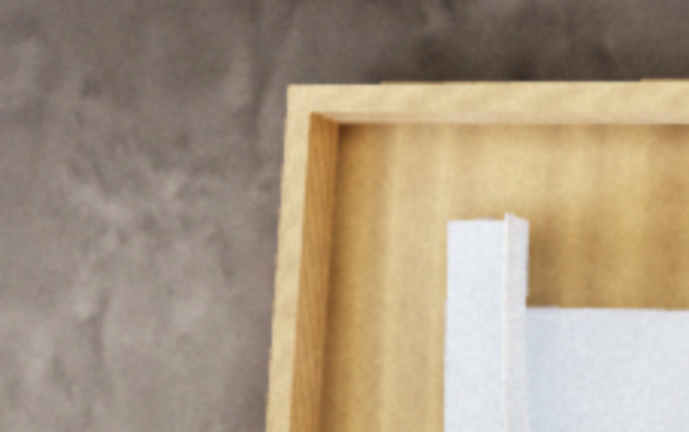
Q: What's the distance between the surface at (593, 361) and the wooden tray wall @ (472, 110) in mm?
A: That's roughly 78 millimetres.
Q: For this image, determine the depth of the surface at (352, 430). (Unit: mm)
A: The surface at (352, 430) sits about 286 millimetres away.
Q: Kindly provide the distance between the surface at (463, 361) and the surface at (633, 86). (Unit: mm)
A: approx 92 millimetres
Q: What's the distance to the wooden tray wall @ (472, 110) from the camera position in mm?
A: I'd say 256 millimetres.
